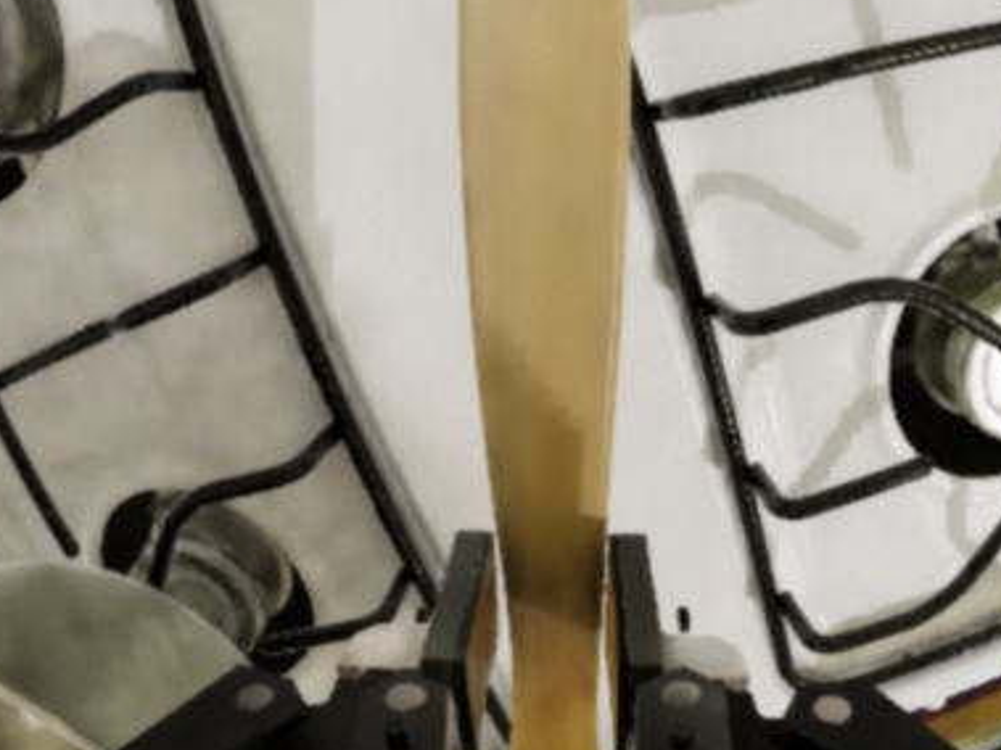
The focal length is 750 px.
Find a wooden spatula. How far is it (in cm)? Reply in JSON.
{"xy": [571, 241], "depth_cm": 10.9}
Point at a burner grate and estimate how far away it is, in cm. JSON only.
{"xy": [957, 40], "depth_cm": 16.5}
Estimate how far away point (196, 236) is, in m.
0.23
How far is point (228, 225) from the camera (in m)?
0.23
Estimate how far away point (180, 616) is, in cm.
18.6
